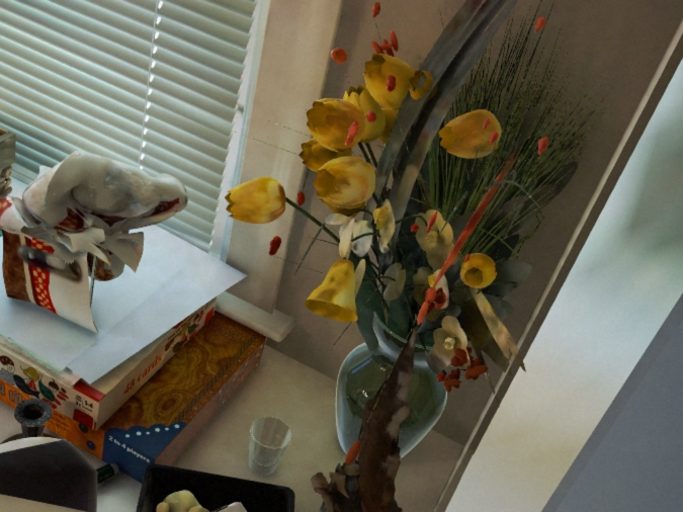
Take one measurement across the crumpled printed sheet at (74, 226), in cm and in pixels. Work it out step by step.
Actual size ≈ 19.7 cm
Edges: (24, 300), (119, 162)
Apparent size = √((119 − 24)² + (300 − 162)²) = 168 px
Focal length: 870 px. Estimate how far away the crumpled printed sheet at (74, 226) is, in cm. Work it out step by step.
Distance = focal length × actual size / apparent size = 870 × 19.7 / 168 = 102.0 cm
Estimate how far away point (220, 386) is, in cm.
109.2
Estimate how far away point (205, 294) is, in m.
1.12
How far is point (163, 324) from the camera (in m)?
1.06
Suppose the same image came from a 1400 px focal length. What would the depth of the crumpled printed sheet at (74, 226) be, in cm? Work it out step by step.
Distance = focal length × actual size / apparent size = 1400 × 19.7 / 168 = 164.2 cm
